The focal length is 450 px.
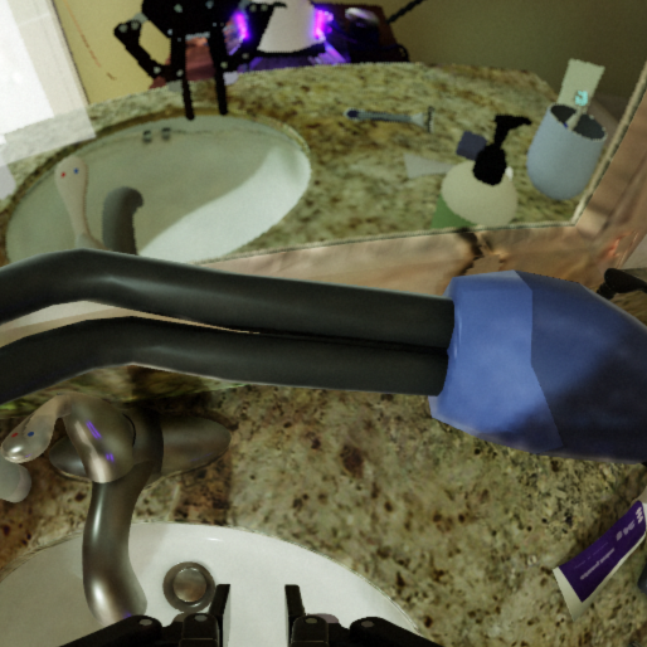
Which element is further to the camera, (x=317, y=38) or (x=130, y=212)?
(x=130, y=212)

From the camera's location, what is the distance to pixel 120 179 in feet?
0.62

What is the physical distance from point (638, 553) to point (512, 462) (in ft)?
0.53

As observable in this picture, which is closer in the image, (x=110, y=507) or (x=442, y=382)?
(x=442, y=382)

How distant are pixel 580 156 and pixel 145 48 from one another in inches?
9.55

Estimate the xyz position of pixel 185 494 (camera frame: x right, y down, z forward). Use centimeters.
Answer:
(-10.6, 13.3, 31.8)

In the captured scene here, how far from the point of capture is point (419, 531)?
0.31m

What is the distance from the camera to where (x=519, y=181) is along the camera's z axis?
24.5 cm

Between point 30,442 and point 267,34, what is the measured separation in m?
0.20

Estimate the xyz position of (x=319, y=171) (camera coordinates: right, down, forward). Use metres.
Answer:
(-0.001, -0.076, 0.216)

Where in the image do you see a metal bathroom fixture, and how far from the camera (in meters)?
[98, 417], 0.244 meters

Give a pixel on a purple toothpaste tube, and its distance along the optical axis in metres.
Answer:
(578, 574), 0.283 metres

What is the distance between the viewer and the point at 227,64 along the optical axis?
0.16 meters

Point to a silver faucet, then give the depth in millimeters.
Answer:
(115,570), 215 millimeters

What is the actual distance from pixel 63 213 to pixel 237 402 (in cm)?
21.5

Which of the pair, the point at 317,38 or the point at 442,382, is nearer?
the point at 442,382

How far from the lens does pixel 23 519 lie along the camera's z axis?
0.29 meters

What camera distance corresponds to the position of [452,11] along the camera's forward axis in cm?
15.2

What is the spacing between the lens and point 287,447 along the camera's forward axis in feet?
1.13

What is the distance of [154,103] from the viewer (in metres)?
0.16
